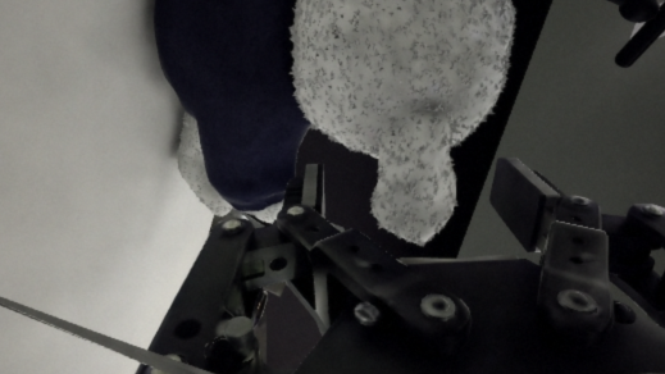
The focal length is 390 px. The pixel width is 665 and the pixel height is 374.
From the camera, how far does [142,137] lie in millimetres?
272

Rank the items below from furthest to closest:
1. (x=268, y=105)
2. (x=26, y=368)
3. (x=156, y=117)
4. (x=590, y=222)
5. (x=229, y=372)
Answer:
(x=156, y=117)
(x=26, y=368)
(x=268, y=105)
(x=590, y=222)
(x=229, y=372)

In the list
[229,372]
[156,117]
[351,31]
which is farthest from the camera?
[156,117]

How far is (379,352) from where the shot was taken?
73 millimetres

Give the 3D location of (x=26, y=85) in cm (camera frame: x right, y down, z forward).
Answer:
(-12.2, -4.0, 15.6)

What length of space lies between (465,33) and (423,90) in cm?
2.7

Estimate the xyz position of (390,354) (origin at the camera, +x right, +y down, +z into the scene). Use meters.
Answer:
(0.011, 0.031, 0.072)

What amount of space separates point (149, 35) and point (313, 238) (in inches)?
7.78

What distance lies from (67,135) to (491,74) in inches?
7.81

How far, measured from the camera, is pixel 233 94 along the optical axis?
0.20m

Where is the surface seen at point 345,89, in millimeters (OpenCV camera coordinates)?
(6, -42, 167)

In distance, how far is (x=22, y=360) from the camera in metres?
0.22

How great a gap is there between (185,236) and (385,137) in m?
0.38

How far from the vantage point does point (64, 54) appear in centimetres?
17.1

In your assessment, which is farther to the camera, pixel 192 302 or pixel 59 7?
pixel 59 7

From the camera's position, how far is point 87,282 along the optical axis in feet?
0.87

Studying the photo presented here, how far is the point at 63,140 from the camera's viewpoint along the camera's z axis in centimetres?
19.0

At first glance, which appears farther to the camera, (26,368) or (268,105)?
(26,368)

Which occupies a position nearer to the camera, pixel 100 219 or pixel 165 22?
pixel 165 22

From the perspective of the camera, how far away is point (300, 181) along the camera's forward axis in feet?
0.49

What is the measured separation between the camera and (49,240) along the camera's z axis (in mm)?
205

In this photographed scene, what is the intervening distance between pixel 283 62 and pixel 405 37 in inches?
2.55

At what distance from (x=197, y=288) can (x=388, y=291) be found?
44 millimetres
